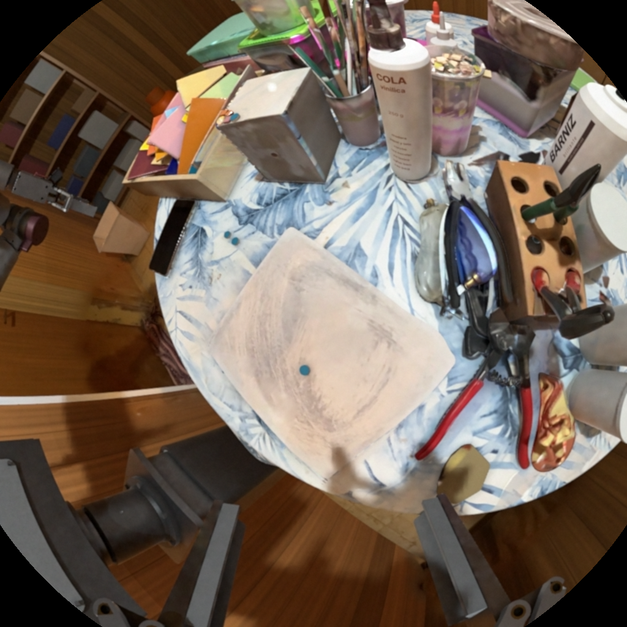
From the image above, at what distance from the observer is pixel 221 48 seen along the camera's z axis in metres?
0.32

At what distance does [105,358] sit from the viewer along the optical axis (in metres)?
1.04

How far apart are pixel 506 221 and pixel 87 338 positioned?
166.4cm

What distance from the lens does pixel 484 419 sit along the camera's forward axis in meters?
0.25

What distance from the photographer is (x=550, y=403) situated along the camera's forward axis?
21.5 centimetres

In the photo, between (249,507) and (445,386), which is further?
(249,507)

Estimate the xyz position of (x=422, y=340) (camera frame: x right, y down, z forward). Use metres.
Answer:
(0.129, 0.032, 0.288)

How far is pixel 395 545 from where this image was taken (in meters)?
0.86

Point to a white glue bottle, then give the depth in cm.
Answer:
(398, 62), 13.8 cm

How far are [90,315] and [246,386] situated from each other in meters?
1.45

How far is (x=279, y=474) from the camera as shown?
22.04 inches

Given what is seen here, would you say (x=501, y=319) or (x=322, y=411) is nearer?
(x=501, y=319)

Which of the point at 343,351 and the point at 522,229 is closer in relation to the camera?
the point at 522,229

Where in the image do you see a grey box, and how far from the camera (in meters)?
(303, 133), 0.266 meters

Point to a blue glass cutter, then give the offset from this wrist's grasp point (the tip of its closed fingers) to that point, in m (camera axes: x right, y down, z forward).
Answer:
(469, 251), offset (0.168, -0.160, 0.145)

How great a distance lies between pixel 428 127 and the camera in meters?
0.22

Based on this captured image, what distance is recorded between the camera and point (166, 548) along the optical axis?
0.27 metres

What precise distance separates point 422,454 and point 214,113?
600 millimetres

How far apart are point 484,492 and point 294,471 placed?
10.43 inches

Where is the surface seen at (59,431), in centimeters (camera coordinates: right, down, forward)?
(-76.4, 35.5, 45.7)
